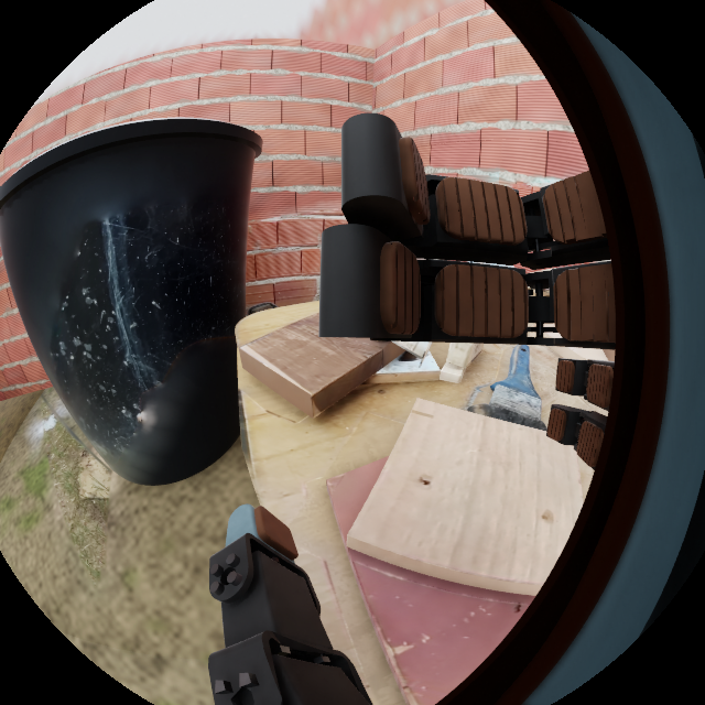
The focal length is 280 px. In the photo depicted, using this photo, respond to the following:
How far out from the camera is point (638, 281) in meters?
0.024

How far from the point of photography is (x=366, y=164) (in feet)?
0.129

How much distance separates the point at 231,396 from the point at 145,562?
75.5 centimetres

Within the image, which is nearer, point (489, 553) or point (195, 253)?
point (489, 553)

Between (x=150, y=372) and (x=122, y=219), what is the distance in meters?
0.426

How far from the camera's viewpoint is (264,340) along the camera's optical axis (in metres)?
0.309

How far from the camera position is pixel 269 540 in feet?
0.239

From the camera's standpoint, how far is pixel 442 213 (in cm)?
6.0

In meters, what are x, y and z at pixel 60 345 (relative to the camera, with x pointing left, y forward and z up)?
(0.793, 0.456, 0.019)

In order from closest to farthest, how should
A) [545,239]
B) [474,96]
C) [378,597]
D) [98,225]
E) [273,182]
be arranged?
[545,239] → [378,597] → [98,225] → [474,96] → [273,182]

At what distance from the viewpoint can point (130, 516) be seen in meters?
0.725

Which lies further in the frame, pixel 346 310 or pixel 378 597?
pixel 378 597

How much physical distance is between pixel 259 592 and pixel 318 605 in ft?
0.089

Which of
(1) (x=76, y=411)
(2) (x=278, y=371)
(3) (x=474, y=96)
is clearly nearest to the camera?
(2) (x=278, y=371)

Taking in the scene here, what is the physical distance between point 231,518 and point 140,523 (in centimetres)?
116.2

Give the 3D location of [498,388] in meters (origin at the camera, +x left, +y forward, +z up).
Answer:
(-0.155, 0.267, -0.038)

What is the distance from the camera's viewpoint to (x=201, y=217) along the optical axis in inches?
23.64

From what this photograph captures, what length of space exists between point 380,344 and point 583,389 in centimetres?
21.3

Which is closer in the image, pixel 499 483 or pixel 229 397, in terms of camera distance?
pixel 499 483

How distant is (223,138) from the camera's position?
530 millimetres

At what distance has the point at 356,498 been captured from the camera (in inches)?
6.82

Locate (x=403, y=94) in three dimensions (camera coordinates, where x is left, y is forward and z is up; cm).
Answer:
(-30.1, 112.0, 151.9)

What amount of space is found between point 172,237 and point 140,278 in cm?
12.8
